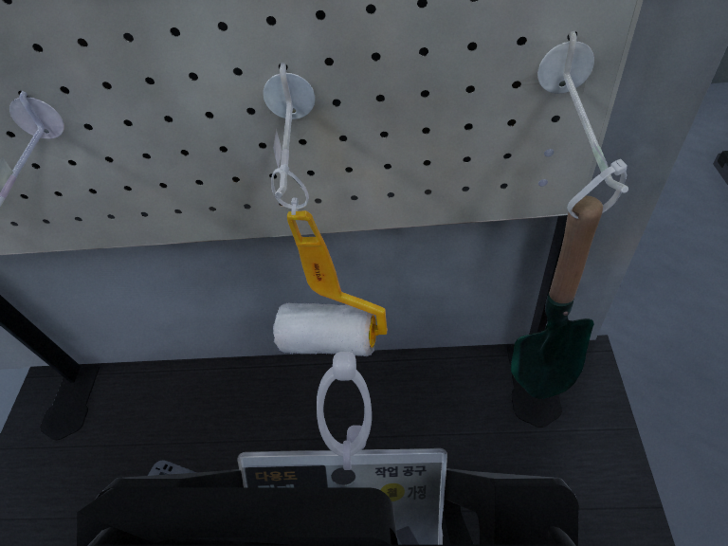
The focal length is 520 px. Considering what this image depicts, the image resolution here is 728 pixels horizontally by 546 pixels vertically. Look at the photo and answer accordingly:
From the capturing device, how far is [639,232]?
0.489 meters

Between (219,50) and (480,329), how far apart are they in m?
0.433

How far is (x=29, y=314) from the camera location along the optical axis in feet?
2.005

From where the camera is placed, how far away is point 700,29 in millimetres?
338

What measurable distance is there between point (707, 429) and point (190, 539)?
1630mm

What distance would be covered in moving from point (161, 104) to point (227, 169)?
0.211 ft

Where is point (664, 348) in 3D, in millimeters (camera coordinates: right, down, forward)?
(881, 221, 1540)

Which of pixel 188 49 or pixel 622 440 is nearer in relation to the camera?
pixel 188 49

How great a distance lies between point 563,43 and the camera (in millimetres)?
310

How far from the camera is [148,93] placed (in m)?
0.341

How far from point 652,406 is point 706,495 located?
0.240 meters

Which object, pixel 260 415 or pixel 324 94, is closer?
pixel 324 94

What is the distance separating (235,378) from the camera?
0.666m

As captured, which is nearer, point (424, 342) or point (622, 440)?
point (622, 440)

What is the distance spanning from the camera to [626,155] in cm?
41.9

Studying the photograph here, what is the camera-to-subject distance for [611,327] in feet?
5.252

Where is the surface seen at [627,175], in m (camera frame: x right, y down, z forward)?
(0.219, -0.081, 0.435)
